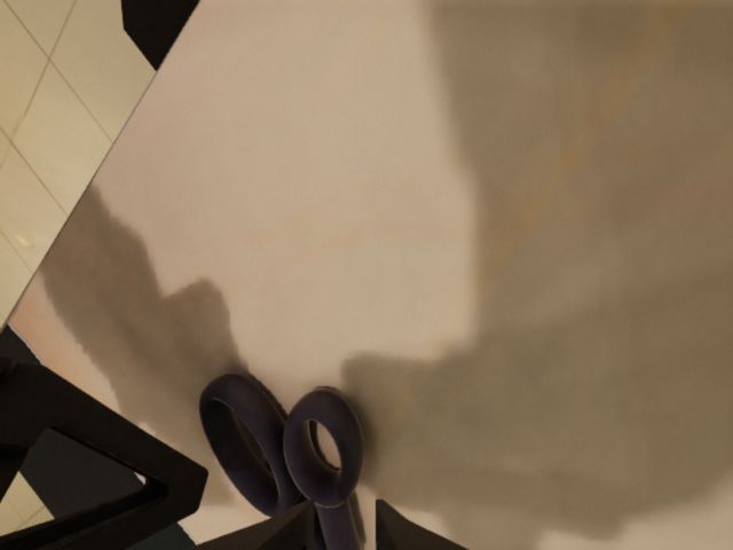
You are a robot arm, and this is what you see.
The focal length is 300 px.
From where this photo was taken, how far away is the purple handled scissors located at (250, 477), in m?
0.146 meters.
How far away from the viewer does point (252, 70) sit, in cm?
11.5 centimeters.
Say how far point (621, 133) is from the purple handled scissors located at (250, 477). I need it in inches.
8.0 inches.
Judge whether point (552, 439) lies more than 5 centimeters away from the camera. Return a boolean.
True
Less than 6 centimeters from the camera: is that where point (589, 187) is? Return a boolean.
False
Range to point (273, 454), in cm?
13.3 centimeters.
